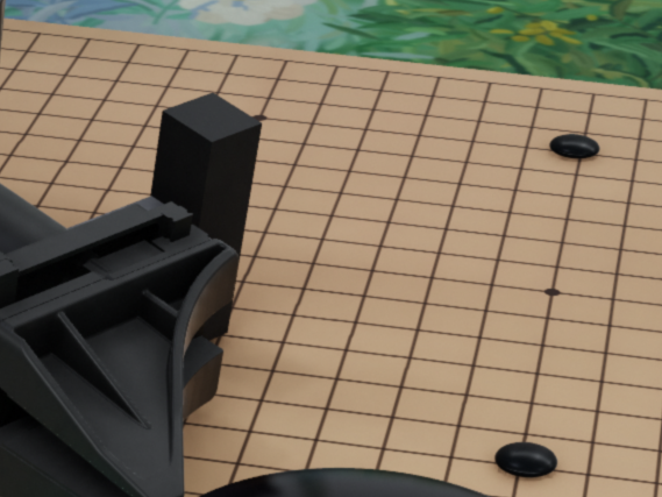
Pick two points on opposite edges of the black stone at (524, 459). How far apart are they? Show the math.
Physical size ≈ 2.2 cm
Edges: (494, 459), (556, 459)
Size in pixels = 556 - 494 = 62 px
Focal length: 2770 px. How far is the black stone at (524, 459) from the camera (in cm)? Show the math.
Depth = focal length × physical size / size in pixels = 2770 × 2.2 / 62 = 98.3 cm
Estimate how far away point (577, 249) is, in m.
1.115
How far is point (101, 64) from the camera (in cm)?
125.4
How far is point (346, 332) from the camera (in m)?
1.041
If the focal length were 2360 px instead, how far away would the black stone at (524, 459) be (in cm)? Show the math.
Depth = focal length × physical size / size in pixels = 2360 × 2.2 / 62 = 83.7 cm
